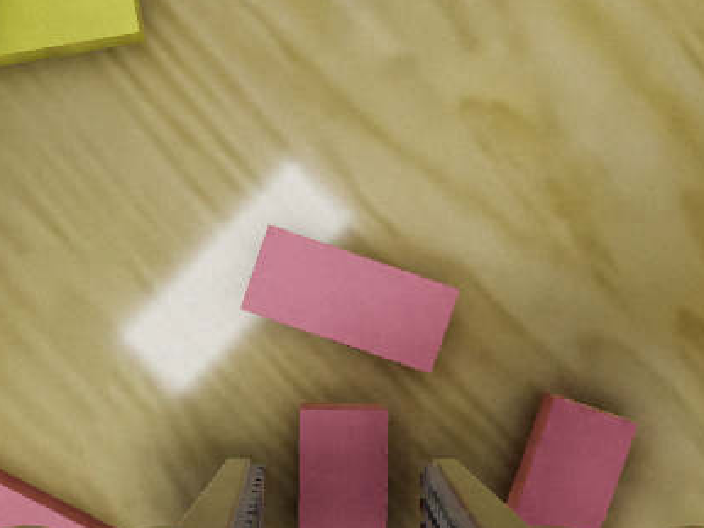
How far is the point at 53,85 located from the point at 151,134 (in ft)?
0.082

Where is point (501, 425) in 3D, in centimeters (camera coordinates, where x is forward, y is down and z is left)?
(18.2, 3.8, -3.5)

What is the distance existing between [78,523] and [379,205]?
0.100 m

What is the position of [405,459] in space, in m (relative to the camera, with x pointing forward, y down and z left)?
(0.180, 0.046, -0.012)

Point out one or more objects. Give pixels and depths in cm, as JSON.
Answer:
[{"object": "yellow block", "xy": [105, 14], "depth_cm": 16.9}]

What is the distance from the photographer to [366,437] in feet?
0.565

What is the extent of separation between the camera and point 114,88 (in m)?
0.176

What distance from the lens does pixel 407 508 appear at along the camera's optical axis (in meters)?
0.180

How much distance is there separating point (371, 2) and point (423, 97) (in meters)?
0.025

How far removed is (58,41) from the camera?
168 mm

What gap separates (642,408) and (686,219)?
45 millimetres

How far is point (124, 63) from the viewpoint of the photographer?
0.176 meters

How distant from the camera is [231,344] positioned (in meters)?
0.178

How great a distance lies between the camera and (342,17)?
179 millimetres

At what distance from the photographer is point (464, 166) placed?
0.594 ft
